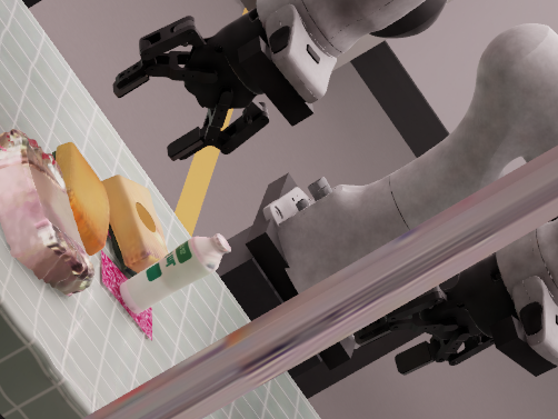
Say the depth of the shiny packet at pixel column 42, row 218. about 412 centimetres
What is the true 3D distance from the shiny packet at pixel column 42, row 218 to the playing card at pixel column 109, row 272? about 21 centimetres
What's the camera depth reading for the playing card at pixel column 109, row 272? about 431 centimetres
I'd like the distance from the camera to the spot at pixel column 362, row 16. about 415 centimetres
depth of the spot at pixel column 331, row 232 about 476 centimetres
Report the point-to-point distance between the spot at pixel column 233, row 128 and the spot at pixel column 256, row 82. about 14 centimetres
Using depth, how far is the spot at pixel column 331, row 232 from the spot at pixel column 152, row 239? about 43 centimetres
what depth is the spot at pixel column 152, row 239 at about 437 centimetres
